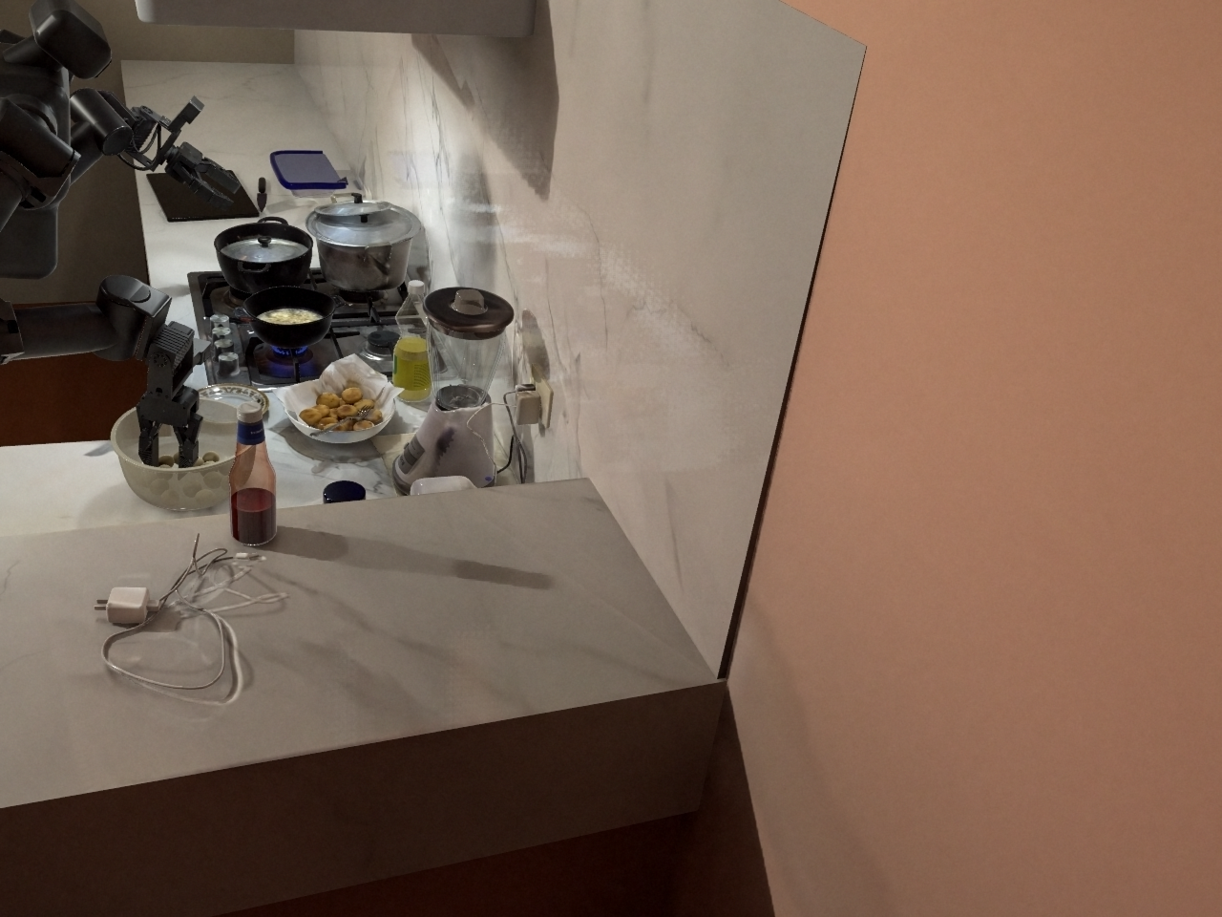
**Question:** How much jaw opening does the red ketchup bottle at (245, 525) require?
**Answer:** The red ketchup bottle at (245, 525) has a width of 0.2 ft.

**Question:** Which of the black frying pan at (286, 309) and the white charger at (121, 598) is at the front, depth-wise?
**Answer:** For the black frying pan at (286, 309) versus the white charger at (121, 598), closer to the camera is the white charger.

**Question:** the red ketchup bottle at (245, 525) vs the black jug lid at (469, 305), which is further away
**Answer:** In this photo, of the red ketchup bottle at (245, 525) and the black jug lid at (469, 305), the more distant one is the black jug lid.

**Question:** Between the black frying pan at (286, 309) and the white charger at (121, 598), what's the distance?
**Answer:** As the crow flies, the black frying pan at (286, 309) to the white charger at (121, 598) is 4.0 ft.

